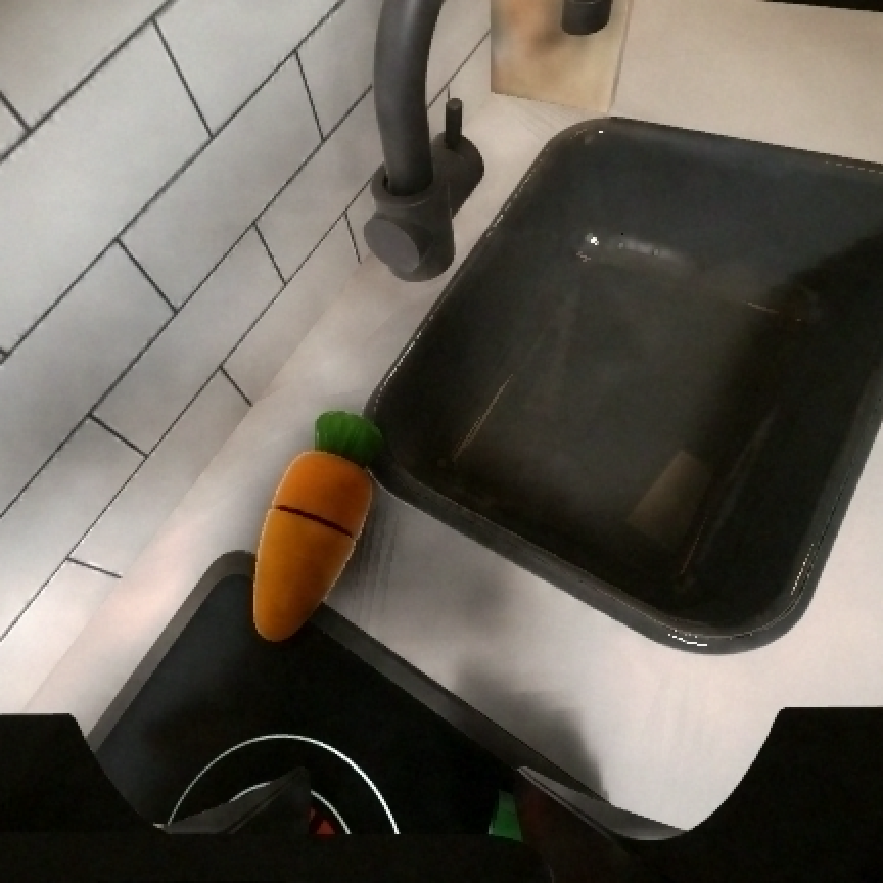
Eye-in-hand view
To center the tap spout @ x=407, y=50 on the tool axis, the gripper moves 0.2 centimeters to the left and 19.6 centimeters up.
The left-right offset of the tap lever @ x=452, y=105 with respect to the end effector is 2.0 centimeters to the right.
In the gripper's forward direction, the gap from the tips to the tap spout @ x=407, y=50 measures 12.3 centimeters.
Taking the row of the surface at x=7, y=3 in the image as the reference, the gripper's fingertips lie below it.
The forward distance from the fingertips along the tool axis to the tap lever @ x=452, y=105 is 17.5 centimeters.
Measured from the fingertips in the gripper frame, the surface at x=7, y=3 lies 9.7 centimeters to the left, 18.4 centimeters up and 4.6 centimeters forward.
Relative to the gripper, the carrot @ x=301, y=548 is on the left.
